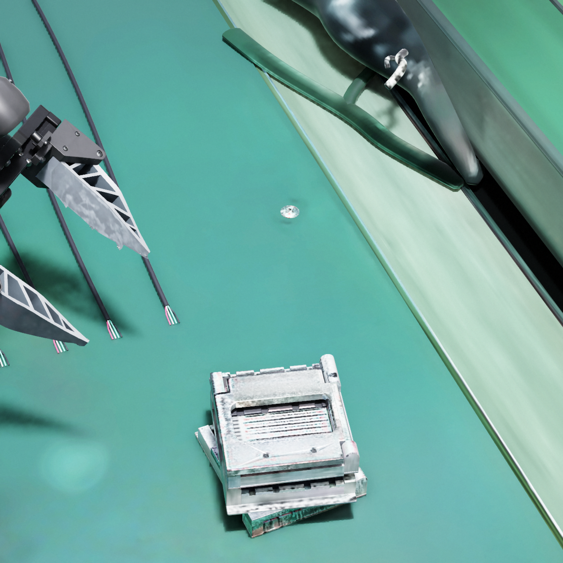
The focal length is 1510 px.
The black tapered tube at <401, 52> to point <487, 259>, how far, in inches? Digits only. 6.7
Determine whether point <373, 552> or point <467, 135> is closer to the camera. point <373, 552>
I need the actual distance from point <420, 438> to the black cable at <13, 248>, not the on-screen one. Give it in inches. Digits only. 12.4
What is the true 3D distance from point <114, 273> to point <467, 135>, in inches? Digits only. 11.0
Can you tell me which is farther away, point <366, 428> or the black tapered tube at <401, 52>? black tapered tube at <401, 52>
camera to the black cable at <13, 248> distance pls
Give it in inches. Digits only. 40.9
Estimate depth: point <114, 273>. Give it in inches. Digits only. 40.5
